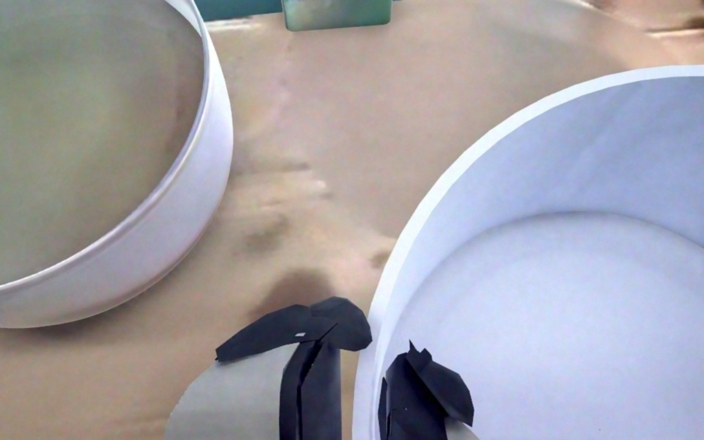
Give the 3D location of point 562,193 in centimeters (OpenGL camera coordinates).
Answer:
(6.8, 0.9, -18.3)

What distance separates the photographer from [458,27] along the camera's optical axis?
1.064ft

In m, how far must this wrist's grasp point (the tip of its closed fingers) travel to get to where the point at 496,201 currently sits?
0.069

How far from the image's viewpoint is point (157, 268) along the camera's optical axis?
0.229 metres

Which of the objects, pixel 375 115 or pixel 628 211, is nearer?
pixel 628 211

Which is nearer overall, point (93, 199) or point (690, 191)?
point (690, 191)

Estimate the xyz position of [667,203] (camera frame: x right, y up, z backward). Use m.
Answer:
(0.102, 0.005, -0.184)

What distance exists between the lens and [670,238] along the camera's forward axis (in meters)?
0.196

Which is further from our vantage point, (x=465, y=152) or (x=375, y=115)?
(x=375, y=115)

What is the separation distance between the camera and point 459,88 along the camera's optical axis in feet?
1.013

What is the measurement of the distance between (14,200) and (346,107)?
0.532 ft

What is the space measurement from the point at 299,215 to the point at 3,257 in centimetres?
12.7

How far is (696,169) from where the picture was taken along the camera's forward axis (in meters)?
0.164

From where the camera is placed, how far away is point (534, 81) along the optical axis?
0.311 meters

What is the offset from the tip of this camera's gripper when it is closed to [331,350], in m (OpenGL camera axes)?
(-0.007, 0.015, 0.034)

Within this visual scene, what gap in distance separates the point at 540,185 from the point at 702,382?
0.087 meters

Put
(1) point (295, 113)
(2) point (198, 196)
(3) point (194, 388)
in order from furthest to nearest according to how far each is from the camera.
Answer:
(1) point (295, 113)
(2) point (198, 196)
(3) point (194, 388)

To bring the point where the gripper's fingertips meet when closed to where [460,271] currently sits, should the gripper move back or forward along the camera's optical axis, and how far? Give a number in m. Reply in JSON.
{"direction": "forward", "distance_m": 0.062}

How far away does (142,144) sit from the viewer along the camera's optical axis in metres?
0.236

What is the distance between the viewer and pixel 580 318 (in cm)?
19.1

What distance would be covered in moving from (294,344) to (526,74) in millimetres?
264

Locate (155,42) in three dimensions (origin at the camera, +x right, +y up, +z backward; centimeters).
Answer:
(-8.8, 8.0, -25.4)

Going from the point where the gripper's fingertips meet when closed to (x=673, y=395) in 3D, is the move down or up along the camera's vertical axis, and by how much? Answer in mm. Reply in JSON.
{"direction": "down", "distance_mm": 20}

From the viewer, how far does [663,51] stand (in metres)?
0.319

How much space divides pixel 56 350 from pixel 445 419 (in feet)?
0.704

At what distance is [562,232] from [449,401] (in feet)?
0.372

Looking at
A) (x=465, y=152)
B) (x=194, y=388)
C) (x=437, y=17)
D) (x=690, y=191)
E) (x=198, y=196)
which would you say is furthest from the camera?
(x=437, y=17)
